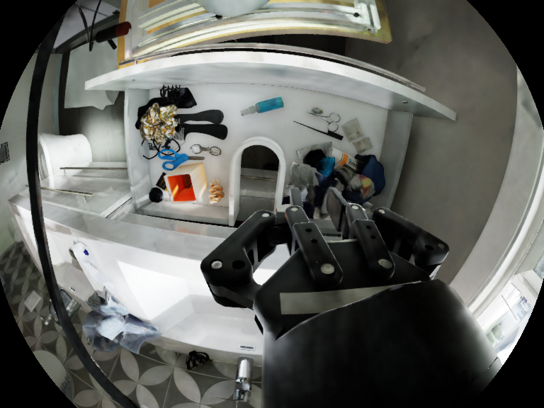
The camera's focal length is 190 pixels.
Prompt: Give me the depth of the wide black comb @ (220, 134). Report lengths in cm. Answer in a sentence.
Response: Relative to the camera, the wide black comb @ (220, 134) sits at a depth of 43.3 cm.

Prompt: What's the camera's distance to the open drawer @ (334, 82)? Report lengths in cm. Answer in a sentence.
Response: The open drawer @ (334, 82) sits 28.0 cm from the camera.

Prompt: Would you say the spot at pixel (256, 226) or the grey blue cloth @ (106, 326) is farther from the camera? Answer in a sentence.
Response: Ranking the spot at pixel (256, 226) and the grey blue cloth @ (106, 326) by depth, the farther comes out as the grey blue cloth @ (106, 326).

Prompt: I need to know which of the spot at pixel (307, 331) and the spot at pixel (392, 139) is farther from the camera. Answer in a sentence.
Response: For the spot at pixel (307, 331) versus the spot at pixel (392, 139), the deeper object is the spot at pixel (392, 139).

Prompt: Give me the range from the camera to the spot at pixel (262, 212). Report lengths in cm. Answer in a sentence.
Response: The picture puts the spot at pixel (262, 212) at a depth of 12.0 cm.

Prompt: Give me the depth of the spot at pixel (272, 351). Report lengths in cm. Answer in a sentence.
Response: The range from the camera to the spot at pixel (272, 351) is 4.3 cm.

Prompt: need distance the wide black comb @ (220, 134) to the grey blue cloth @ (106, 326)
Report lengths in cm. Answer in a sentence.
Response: The vector from the wide black comb @ (220, 134) to the grey blue cloth @ (106, 326) has a length of 56.6 cm.

